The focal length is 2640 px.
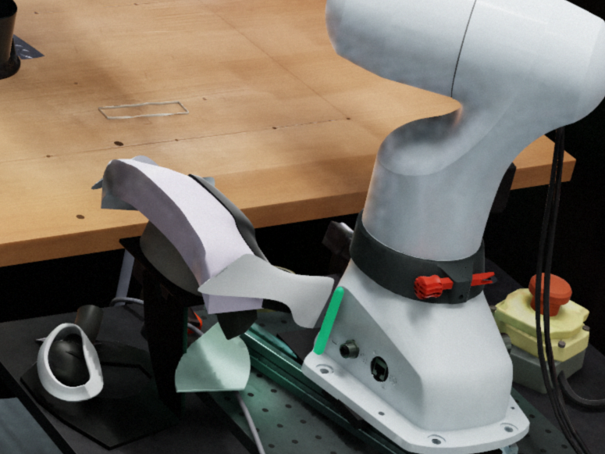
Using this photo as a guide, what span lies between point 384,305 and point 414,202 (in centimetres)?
10.1

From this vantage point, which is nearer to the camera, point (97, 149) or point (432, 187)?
point (432, 187)

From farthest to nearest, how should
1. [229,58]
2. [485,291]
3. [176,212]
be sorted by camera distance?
1. [229,58]
2. [485,291]
3. [176,212]

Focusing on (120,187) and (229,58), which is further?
(229,58)

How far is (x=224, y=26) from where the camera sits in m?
3.086

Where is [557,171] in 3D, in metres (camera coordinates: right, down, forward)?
(0.228, -0.050, 2.364)

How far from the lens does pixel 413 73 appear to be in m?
2.277

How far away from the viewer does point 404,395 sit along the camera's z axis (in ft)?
7.690

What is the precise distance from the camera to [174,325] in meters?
2.357

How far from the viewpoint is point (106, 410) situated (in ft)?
7.709

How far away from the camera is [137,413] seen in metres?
2.356

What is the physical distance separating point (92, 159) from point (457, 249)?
0.532 meters

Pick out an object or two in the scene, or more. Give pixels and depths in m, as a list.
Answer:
- white curved shell (218, 240): 2.233 m

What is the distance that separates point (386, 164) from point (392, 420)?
0.743 feet

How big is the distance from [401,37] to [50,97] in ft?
2.219

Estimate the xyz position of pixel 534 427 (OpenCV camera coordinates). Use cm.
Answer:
(21.6, 18.6, 246.6)

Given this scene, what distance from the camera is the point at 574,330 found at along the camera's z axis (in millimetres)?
2545

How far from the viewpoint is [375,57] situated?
7.476ft
